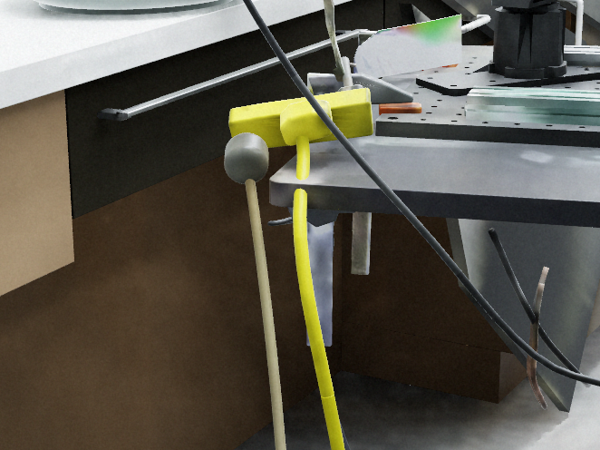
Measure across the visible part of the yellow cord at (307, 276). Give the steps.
Real span: about 15.3 cm
Endpoints: (296, 190), (324, 397)
Apparent span = sqrt((324 - 296)^2 + (397 - 190)^2) = 209 px
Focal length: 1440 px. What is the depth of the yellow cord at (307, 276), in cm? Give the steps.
Distance = focal length * real span / apparent span = 1440 * 15.3 / 209 = 105.4 cm
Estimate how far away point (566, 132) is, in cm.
113.5
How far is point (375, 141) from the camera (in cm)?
117.3
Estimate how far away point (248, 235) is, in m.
2.346
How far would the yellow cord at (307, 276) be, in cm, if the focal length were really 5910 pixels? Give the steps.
Distance = focal length * real span / apparent span = 5910 * 15.3 / 209 = 432.6 cm
